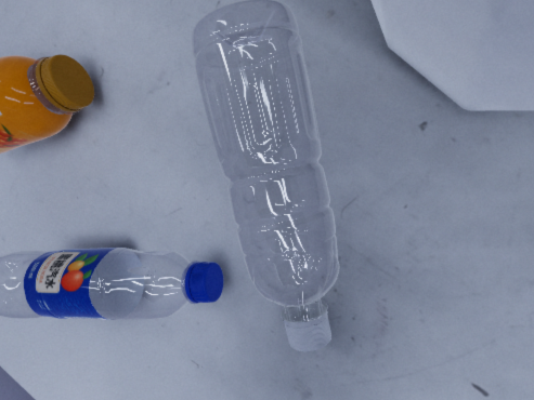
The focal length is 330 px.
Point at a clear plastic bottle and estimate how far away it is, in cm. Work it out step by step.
Position in the image: (256, 105)
Edges: (238, 1), (300, 327)
Size in pixels = √((300 - 238)² + (327 - 1)²) = 332 px
Physical size ≈ 19.1 cm
Depth = focal length × physical size / size in pixels = 330 × 19.1 / 332 = 19.0 cm
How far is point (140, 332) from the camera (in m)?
0.326
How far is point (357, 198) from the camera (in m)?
0.233
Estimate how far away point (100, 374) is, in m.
0.358
